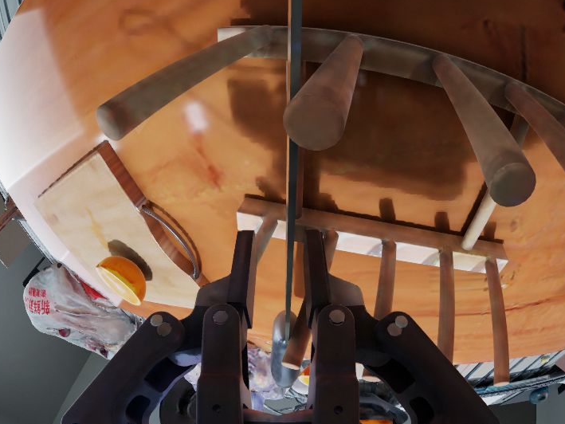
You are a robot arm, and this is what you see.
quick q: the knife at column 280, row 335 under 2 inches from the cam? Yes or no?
no
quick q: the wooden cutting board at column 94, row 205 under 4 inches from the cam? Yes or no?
no
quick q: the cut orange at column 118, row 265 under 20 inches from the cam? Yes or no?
yes
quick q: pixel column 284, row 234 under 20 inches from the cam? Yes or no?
yes
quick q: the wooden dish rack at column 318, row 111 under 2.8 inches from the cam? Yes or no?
yes
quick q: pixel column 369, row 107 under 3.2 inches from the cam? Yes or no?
no
